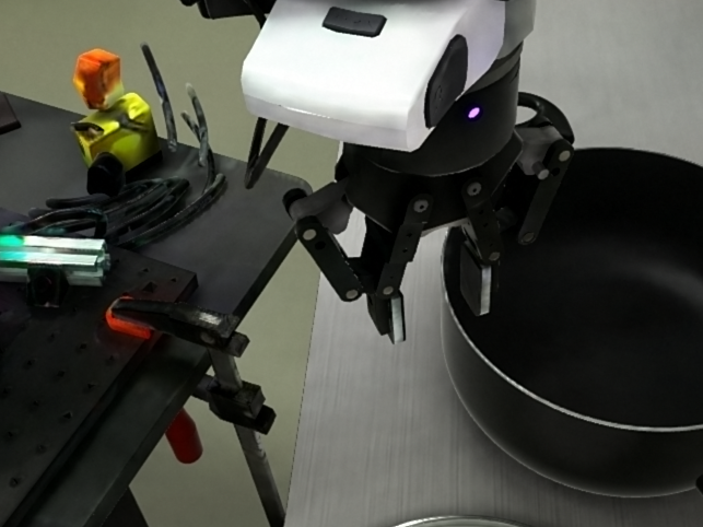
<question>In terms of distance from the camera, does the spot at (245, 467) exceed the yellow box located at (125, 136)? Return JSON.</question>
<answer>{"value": true}</answer>
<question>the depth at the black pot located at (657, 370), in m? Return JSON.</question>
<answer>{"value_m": 0.655}</answer>
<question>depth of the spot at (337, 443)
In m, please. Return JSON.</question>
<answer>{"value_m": 0.636}</answer>
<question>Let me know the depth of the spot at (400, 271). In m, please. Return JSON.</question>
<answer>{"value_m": 0.431}</answer>
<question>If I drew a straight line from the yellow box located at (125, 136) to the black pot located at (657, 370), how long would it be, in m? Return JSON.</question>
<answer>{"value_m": 0.456}</answer>
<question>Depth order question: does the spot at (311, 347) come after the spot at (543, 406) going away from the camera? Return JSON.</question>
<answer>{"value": true}</answer>
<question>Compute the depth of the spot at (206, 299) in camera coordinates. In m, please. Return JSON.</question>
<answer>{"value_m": 0.698}</answer>
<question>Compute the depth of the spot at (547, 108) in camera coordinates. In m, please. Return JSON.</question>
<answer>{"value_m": 0.697}</answer>
